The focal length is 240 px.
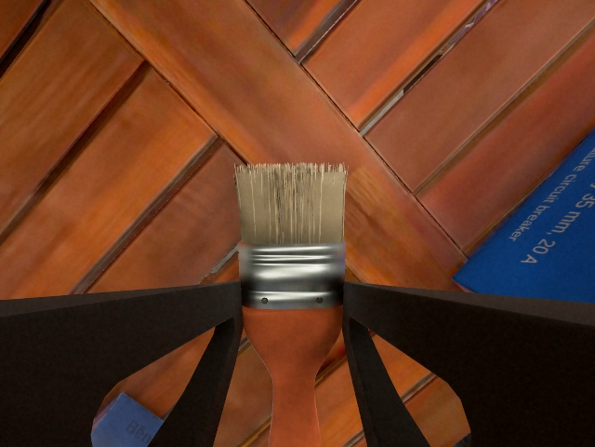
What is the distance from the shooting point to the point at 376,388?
0.058m

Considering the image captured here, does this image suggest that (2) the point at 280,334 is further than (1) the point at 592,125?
No

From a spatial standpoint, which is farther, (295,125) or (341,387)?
(341,387)

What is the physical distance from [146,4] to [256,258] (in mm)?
122

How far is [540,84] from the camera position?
0.113 metres

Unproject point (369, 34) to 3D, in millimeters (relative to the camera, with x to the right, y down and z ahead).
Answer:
(33, -86, 108)

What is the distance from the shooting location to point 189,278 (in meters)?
0.124

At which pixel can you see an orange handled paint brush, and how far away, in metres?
(274, 249), 0.074 metres

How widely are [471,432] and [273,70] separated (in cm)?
12.8

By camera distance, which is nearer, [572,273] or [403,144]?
[572,273]

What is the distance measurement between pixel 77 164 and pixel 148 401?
0.133 m

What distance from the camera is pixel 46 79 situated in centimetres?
10.7

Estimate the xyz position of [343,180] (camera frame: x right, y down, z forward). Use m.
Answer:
(0.014, -0.013, 0.074)

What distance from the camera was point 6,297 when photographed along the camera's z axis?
12.3cm

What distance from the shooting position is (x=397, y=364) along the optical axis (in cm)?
13.6

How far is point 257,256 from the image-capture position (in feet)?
0.247

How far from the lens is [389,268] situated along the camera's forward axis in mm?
126
